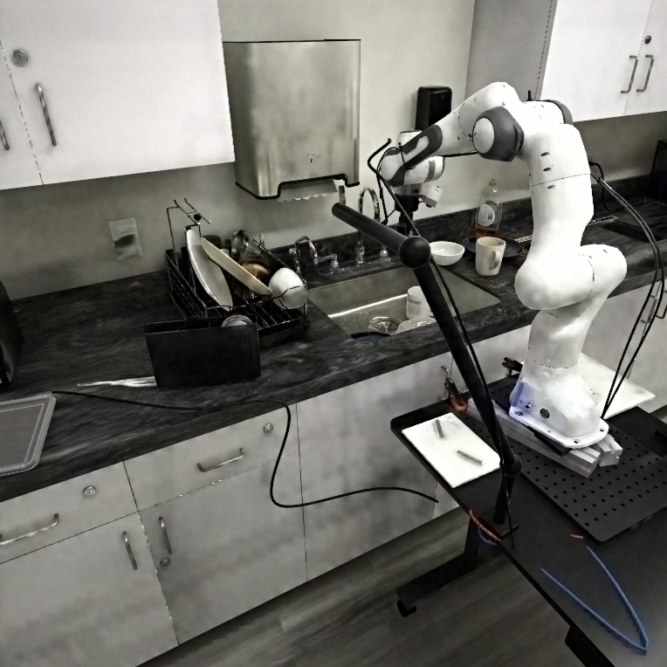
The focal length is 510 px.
what depth is the utensil holder seen at (238,361) at
Use metres.
roughly 1.17 m
Camera distance of the cabinet door seen at (219,564) (metres)?
roughly 1.35 m
What is the distance between the camera and the point at (663,211) (metres)?
roughly 2.29 m
does the point at (426,237) sit closer to the lens than the point at (619,167) does
Reply YES or NO.
YES
So which is further, the point at (593,601) or the point at (259,519)?
the point at (259,519)
does the point at (243,224) sit further than 2 m away from the lens
Reply YES or NO.
NO
Please compute the straight-line distance between the cabinet door seen at (219,564) and the point at (426,237). Use metres.
roughly 1.34 m
